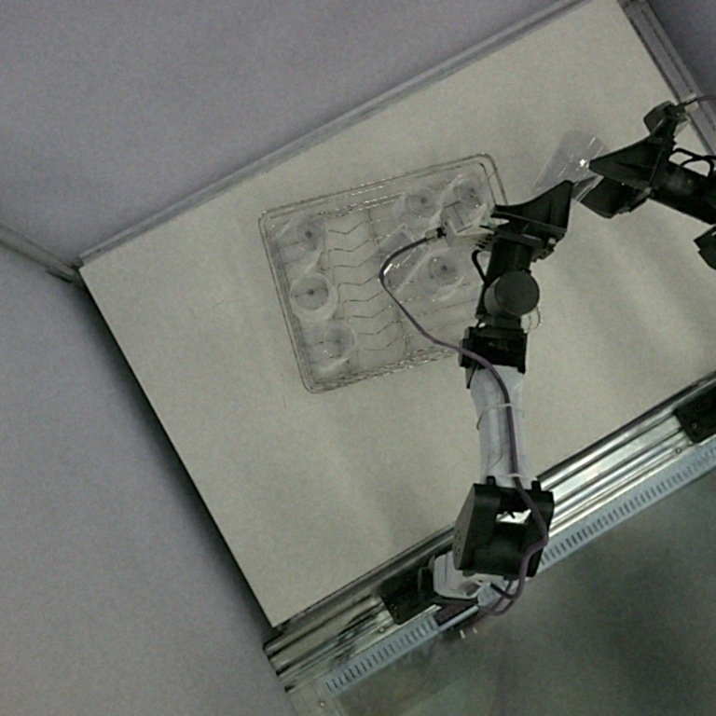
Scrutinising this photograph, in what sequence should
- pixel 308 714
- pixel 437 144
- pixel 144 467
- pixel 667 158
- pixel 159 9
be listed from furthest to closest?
pixel 437 144 > pixel 308 714 > pixel 144 467 > pixel 667 158 > pixel 159 9

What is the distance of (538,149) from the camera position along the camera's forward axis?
121.1cm

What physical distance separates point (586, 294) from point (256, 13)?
0.73 metres

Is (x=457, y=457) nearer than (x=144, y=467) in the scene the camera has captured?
No

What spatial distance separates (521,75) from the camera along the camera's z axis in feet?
4.01

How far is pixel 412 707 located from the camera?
1.13 metres

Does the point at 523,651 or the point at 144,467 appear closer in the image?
the point at 144,467

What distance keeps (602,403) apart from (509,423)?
1.513ft

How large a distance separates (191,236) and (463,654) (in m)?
0.87

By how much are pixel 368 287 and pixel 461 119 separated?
1.164 ft

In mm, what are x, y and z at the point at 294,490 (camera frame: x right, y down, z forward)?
(-110, 229, 1141)

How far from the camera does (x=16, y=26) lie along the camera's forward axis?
2.069 feet

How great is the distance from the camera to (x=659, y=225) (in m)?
1.21

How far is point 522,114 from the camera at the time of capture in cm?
121.5

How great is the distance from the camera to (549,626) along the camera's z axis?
3.774ft

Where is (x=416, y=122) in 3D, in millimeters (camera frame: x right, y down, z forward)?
(106, -428, 1205)

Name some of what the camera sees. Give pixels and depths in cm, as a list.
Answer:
- wire dish rack (323, 196): 107.4 cm
- clear cup (319, 357): 105.0 cm

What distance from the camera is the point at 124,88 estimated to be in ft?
2.64
